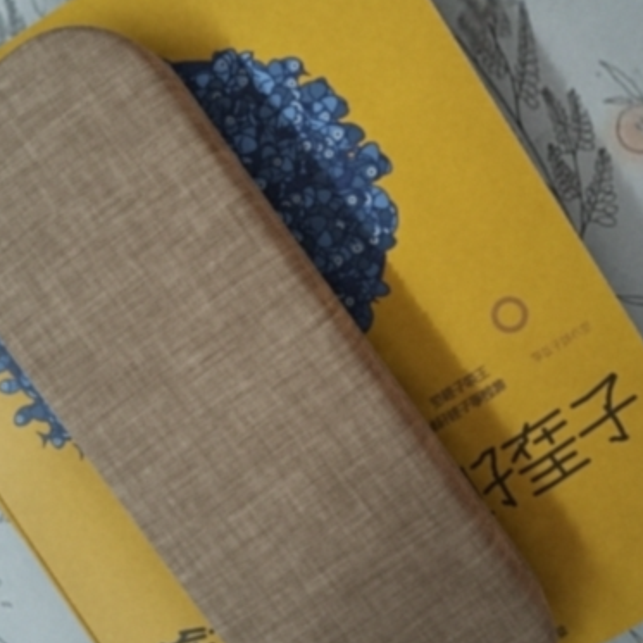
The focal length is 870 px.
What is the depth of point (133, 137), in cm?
17.0
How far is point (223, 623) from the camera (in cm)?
17.7
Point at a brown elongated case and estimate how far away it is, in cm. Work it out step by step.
Position in the image: (362, 519)
Endpoints: (112, 491), (351, 317)
Size in the image = sqrt((351 - 112)^2 + (491 - 317)^2) = 296 px
Actual size: about 6.0 cm
Distance = focal length * actual size / size in the image = 870 * 6.0 / 296 = 17.6 cm
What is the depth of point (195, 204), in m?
0.170
